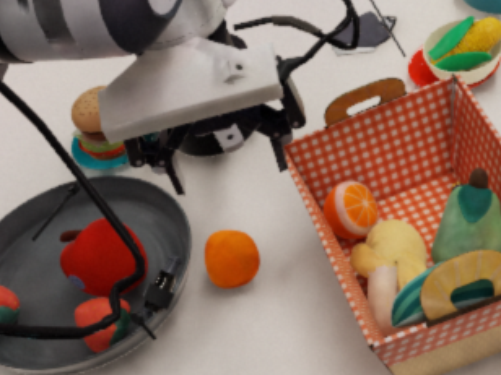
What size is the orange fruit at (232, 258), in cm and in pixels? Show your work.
Physical span: about 5.5 cm
Opposite edges: (232, 230), (232, 288)
Apparent span = 288 - 230 = 58 px
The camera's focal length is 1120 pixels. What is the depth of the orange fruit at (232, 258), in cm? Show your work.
Distance = focal length * physical span / apparent span = 1120 * 5.5 / 58 = 106.2 cm
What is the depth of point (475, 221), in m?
0.953
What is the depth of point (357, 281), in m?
1.018
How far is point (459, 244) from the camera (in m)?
0.958
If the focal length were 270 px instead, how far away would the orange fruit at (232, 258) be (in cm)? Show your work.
Distance = focal length * physical span / apparent span = 270 * 5.5 / 58 = 25.6 cm
